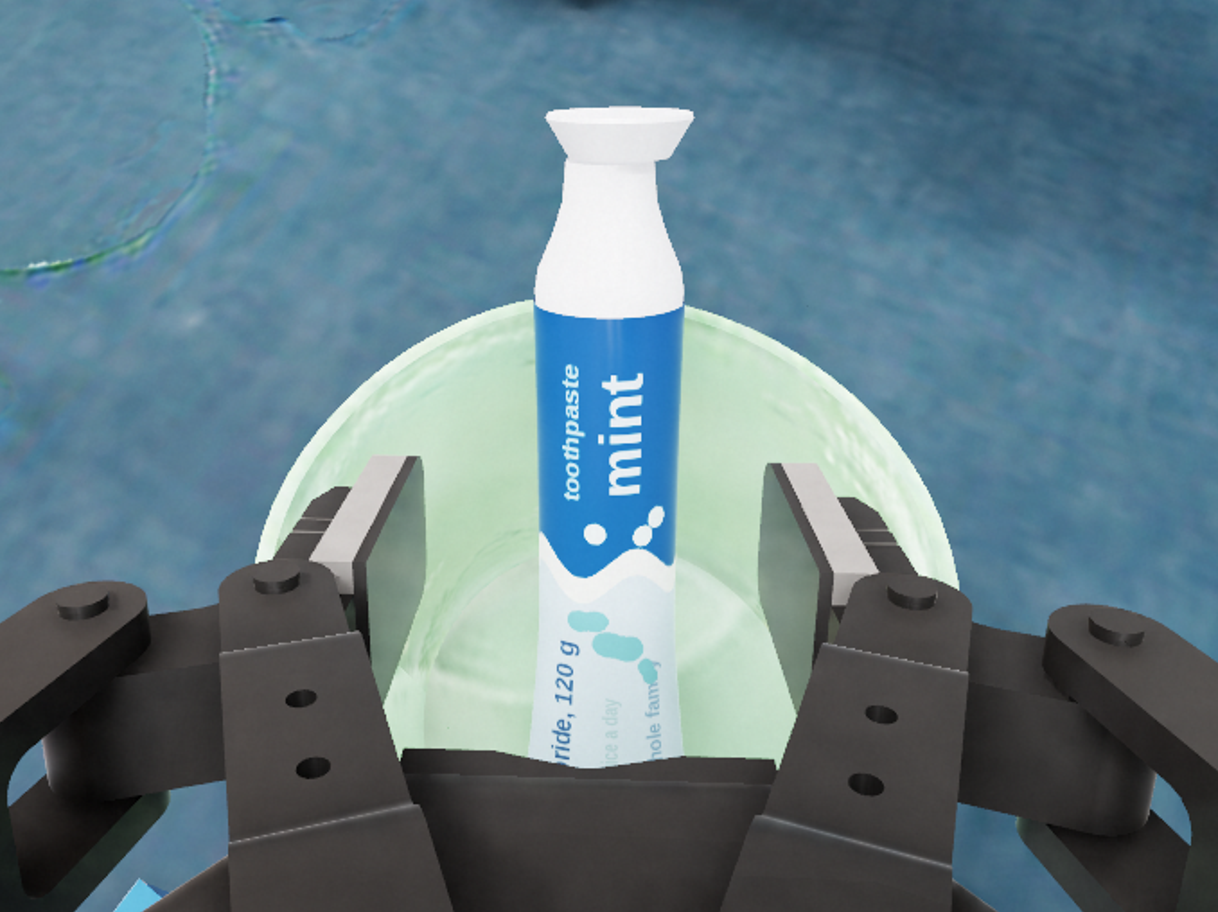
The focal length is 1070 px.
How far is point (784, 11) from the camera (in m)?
0.492
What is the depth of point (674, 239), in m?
0.421
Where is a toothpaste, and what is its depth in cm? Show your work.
Location: (626, 458)
Opposite edges: (537, 436), (678, 438)
Size in the image = sqrt((678 - 537)^2 + (438 - 436)^2) = 141 px
Physical size: about 3.3 cm
Depth = focal length * physical size / size in the image = 1070 * 3.3 / 141 = 25.0 cm
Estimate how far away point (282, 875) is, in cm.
6.3
